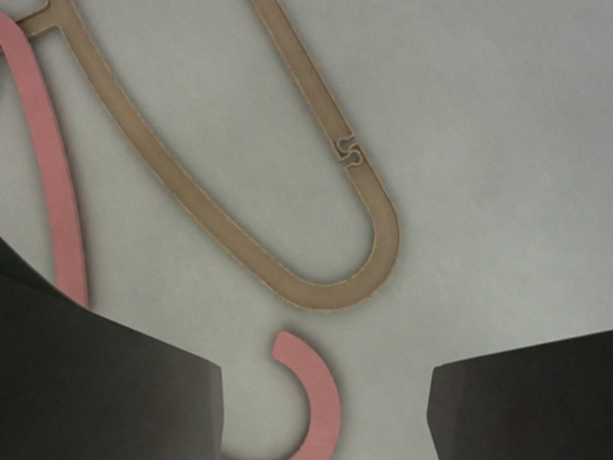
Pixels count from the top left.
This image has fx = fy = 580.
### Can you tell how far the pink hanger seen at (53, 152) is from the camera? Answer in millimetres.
About 290 mm from the camera.

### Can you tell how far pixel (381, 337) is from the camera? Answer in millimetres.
About 278 mm from the camera.

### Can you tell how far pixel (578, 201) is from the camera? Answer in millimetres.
About 288 mm from the camera.

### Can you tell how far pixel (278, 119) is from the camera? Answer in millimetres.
About 301 mm from the camera.

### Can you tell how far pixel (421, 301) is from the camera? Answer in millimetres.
About 281 mm from the camera.

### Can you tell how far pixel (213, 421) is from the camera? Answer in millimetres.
About 85 mm from the camera.

